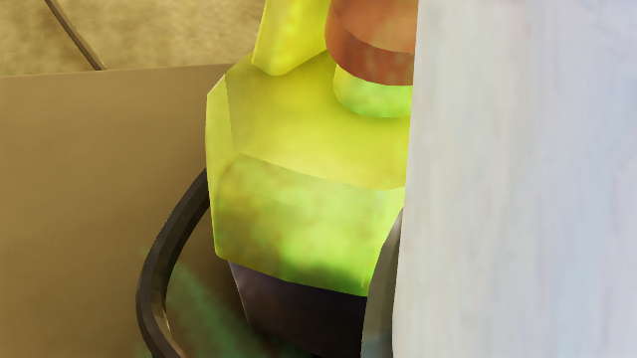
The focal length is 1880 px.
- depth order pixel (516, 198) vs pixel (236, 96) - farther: Pixel (236, 96)
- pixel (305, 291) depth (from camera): 45.5cm
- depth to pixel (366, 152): 43.5cm
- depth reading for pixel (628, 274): 16.2cm
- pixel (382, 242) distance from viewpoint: 43.3cm
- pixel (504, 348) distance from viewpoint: 18.4cm
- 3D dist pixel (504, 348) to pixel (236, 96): 27.6cm
